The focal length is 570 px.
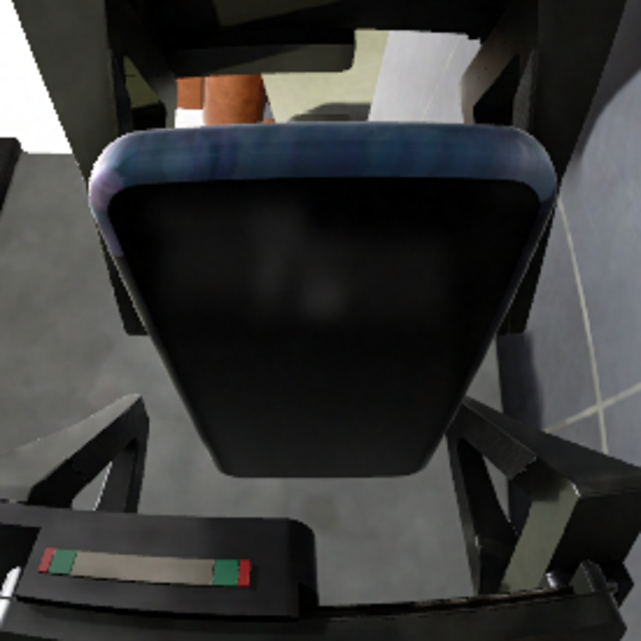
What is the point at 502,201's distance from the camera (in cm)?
8.5

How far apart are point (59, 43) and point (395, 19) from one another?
0.08 meters

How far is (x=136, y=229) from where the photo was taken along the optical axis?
8.9 centimetres

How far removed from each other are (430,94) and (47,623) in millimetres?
655

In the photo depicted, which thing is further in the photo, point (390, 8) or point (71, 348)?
point (71, 348)

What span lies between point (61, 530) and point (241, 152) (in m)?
0.07

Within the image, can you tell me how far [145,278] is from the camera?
0.10 meters

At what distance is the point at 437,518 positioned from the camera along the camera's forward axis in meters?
0.37

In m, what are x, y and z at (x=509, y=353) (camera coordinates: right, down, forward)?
(0.142, 0.024, 0.415)

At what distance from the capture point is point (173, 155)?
7.9 centimetres

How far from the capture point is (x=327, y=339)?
119 mm

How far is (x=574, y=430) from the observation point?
0.32 meters

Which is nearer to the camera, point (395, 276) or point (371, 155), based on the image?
point (371, 155)

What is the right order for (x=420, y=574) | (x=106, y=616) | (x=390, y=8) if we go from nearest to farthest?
(x=106, y=616), (x=390, y=8), (x=420, y=574)

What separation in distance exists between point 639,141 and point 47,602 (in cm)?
32.6

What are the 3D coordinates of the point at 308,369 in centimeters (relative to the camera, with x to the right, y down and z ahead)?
(-0.3, 1.1, 13.1)

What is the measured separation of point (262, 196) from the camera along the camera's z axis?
0.276 feet

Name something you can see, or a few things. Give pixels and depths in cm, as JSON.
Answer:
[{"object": "black phone", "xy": [292, 273], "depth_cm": 10.0}]
